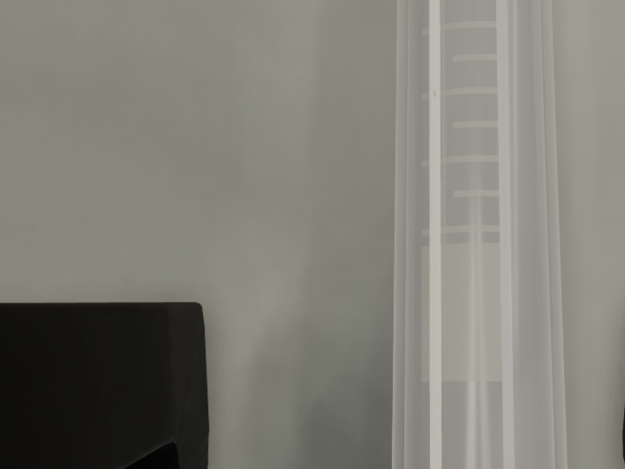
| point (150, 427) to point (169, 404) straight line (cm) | 0.5 |
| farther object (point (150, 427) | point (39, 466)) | point (150, 427) |
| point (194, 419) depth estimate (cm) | 8.5 |
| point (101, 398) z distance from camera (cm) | 5.7 |
